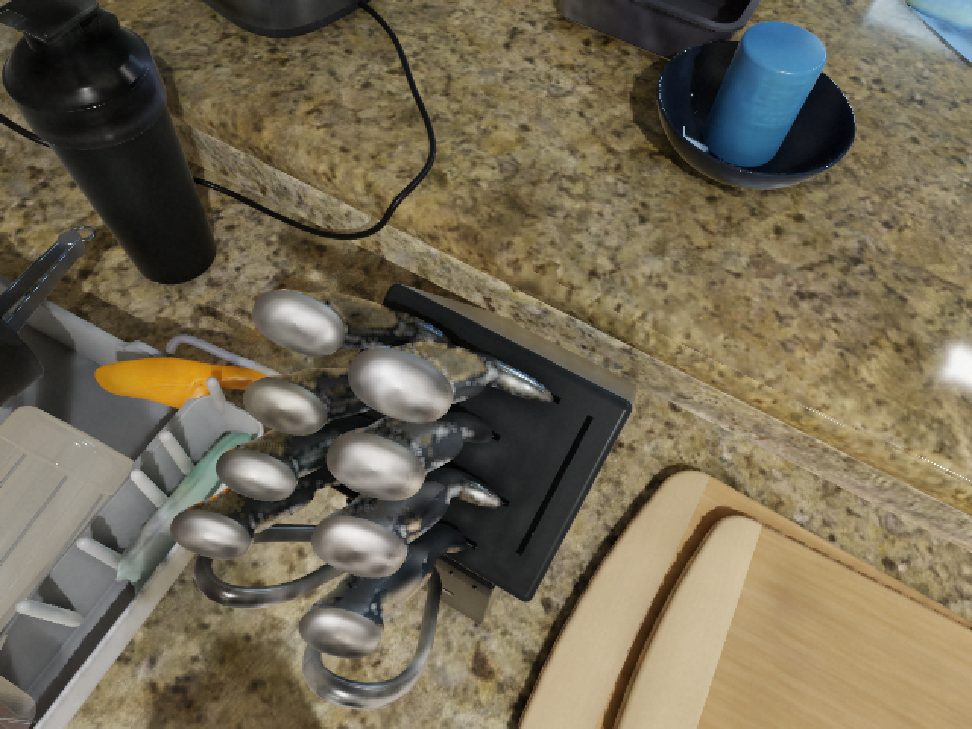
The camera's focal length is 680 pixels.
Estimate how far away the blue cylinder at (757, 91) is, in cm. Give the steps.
Physical span ≈ 5.8 cm
Edge pixels: (726, 76), (798, 112)
Span in pixels = √((798 - 726)² + (112 - 76)²) = 80 px
Distance = focal length × physical span / span in pixels = 680 × 5.8 / 80 = 49.3 cm
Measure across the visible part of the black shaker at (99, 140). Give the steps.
Physical span ≈ 8.4 cm
Edge pixels: (63, 165), (166, 96)
Span in pixels = √((166 - 63)² + (165 - 96)²) = 124 px
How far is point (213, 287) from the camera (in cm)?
58.5
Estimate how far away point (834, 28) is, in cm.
63.7
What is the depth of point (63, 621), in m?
0.38
